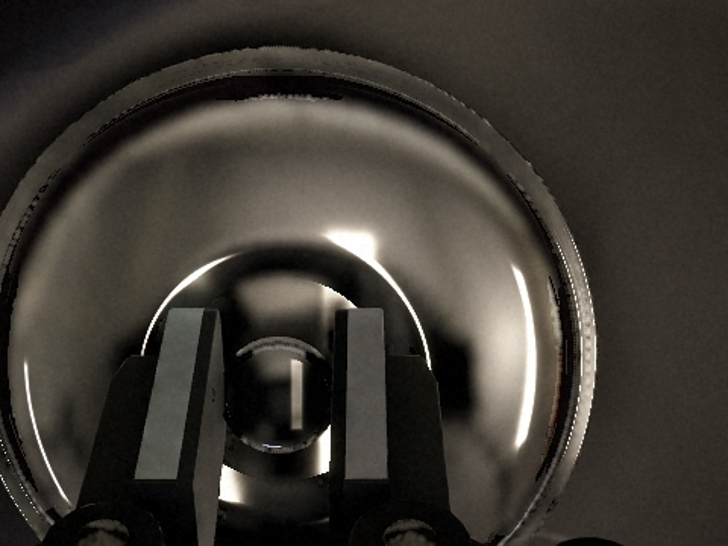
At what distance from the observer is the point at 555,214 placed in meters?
0.167

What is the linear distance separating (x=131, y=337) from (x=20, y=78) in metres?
0.046

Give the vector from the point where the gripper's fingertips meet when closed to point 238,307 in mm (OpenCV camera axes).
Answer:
(-6, -7, 2)

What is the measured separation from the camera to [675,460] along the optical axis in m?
0.197

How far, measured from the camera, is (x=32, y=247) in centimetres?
16.2

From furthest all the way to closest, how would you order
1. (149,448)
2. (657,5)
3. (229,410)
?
1. (657,5)
2. (229,410)
3. (149,448)

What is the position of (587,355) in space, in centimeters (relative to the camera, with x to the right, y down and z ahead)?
(3.3, 1.2, 17.1)

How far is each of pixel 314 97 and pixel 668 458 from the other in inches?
3.49

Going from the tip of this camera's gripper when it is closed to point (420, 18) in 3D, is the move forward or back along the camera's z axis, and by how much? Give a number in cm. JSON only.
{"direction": "forward", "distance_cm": 1.9}

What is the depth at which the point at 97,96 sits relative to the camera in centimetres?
18.0

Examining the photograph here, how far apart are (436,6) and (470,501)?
7.5 cm

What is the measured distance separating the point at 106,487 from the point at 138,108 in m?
0.057

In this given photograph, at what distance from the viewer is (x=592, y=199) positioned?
0.186 m

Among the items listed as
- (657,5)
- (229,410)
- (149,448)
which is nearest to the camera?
(149,448)

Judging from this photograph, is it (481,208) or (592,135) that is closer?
(481,208)

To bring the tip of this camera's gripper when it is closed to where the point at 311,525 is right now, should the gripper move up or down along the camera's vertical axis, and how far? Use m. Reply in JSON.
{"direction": "down", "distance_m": 0.025}

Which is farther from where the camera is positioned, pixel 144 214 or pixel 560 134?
pixel 560 134

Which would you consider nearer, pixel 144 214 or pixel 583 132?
pixel 144 214

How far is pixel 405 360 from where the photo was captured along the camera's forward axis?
15.0 cm

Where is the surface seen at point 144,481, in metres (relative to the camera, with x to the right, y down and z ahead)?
(-0.023, 0.022, 0.123)

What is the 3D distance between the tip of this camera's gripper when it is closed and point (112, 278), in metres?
0.026

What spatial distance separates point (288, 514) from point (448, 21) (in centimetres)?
7.8

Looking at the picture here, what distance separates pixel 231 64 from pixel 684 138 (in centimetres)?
7.3

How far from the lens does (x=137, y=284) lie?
16.1cm

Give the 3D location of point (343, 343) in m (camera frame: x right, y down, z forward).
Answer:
(-0.003, 0.009, 0.145)

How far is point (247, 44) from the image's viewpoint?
0.179 meters

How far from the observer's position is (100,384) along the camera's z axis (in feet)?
0.537
